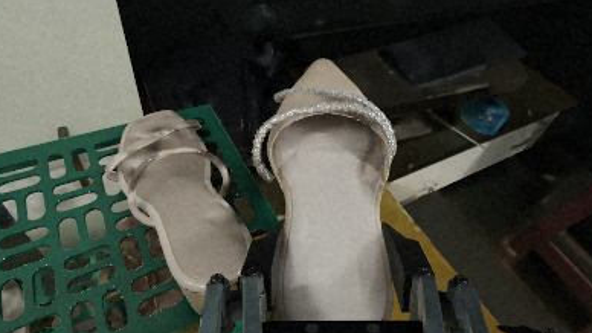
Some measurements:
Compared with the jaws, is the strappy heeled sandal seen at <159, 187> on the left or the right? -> The strappy heeled sandal seen at <159, 187>? left.
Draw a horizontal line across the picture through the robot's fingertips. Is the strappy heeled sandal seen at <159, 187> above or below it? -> The strappy heeled sandal seen at <159, 187> appears above the robot's fingertips in the picture.
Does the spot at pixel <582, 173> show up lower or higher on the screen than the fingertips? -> In the photo, the spot at pixel <582, 173> appears higher than the fingertips.
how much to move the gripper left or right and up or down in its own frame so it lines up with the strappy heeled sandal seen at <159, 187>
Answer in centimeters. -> Move the gripper 15.3 centimetres to the left and 2.2 centimetres down.
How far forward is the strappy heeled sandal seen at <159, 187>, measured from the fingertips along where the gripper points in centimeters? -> Estimated 11.2 centimetres.
